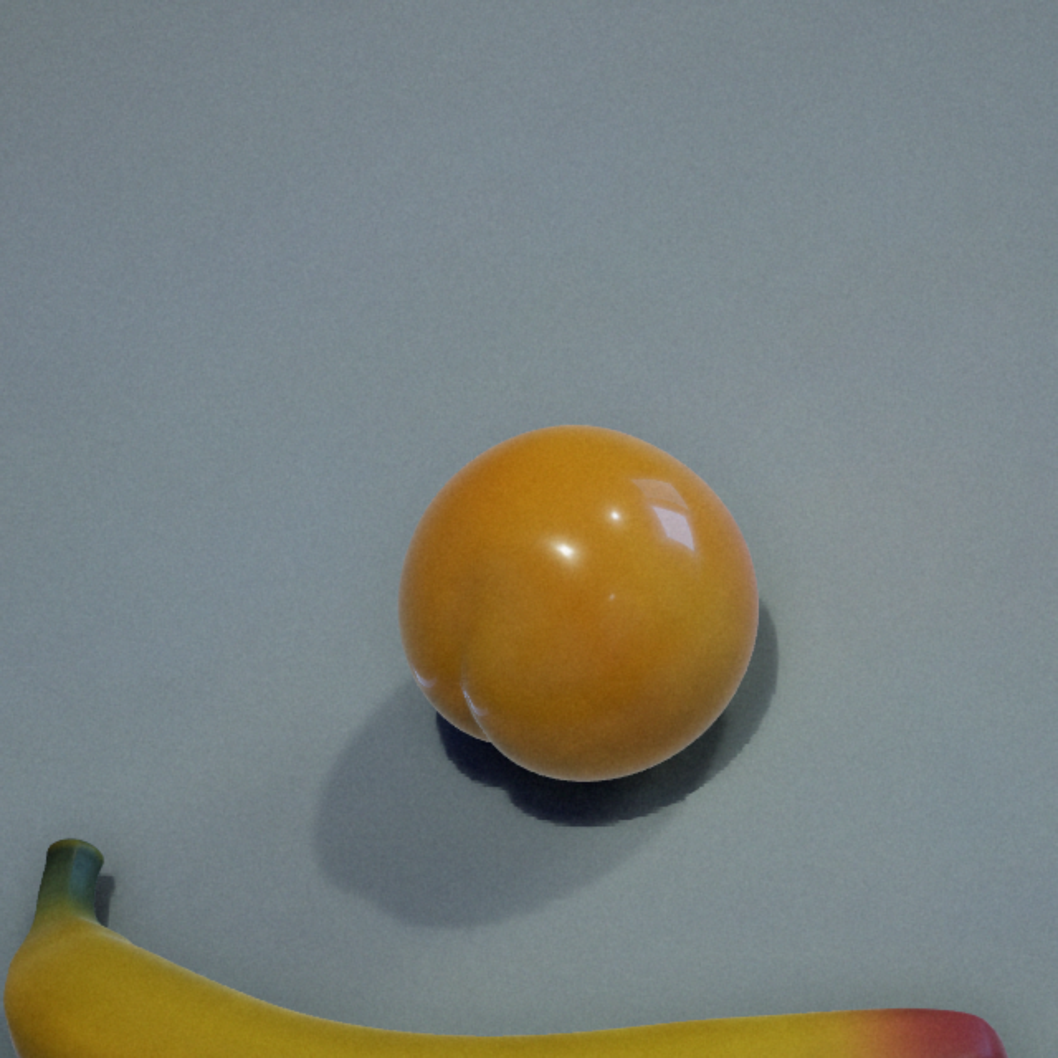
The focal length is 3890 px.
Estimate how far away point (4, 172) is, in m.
0.824
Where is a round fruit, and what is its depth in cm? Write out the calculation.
Pixel: (566, 533)
Opposite edges: (426, 509), (734, 694)
Size in pixels = sqrt((734 - 426)^2 + (694 - 509)^2) = 359 px
Actual size ≈ 6.0 cm
Distance from the camera = focal length * actual size / size in pixels = 3890 * 6.0 / 359 = 65.0 cm
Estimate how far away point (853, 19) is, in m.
0.773
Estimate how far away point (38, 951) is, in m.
0.651
